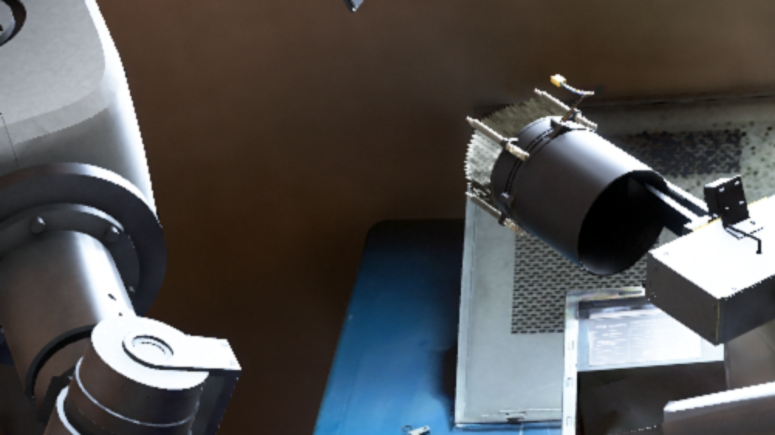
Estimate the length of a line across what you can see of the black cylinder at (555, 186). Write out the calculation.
True span ≈ 10.4 cm
Opposite edges: (519, 233), (597, 133)
Span in pixels = √((597 − 519)² + (233 − 133)²) = 127 px
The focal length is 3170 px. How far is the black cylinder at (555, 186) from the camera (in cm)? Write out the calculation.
Distance = focal length × true span / span in pixels = 3170 × 10.4 / 127 = 259.6 cm
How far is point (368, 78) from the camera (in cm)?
316.1
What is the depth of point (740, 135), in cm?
310.4
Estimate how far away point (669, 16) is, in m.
3.08
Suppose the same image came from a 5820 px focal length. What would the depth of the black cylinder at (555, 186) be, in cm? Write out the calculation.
Distance = focal length × true span / span in pixels = 5820 × 10.4 / 127 = 476.6 cm
